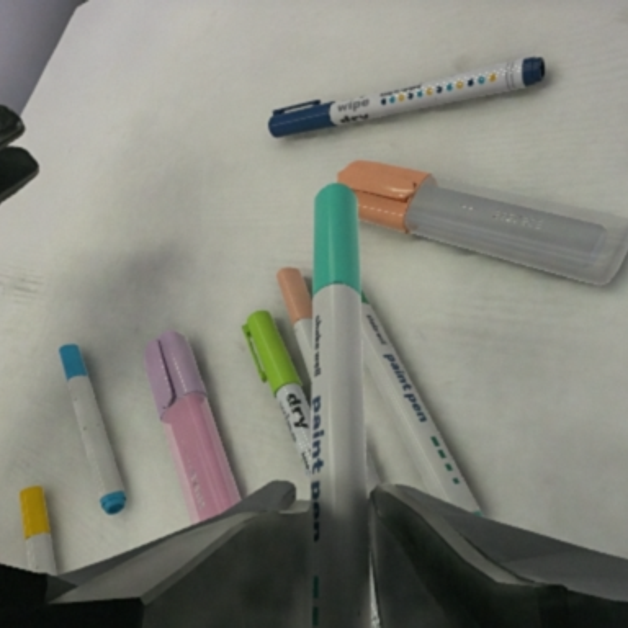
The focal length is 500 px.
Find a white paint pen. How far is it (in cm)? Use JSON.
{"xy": [412, 412], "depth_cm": 17.3}
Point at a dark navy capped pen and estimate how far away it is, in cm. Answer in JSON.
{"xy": [457, 92], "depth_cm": 21.9}
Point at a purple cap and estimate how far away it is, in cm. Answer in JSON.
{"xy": [179, 370], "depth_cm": 24.4}
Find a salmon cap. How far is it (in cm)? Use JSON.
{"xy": [293, 280], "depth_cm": 23.0}
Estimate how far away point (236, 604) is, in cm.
3.1
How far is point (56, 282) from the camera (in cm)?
39.1
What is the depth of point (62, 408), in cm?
31.9
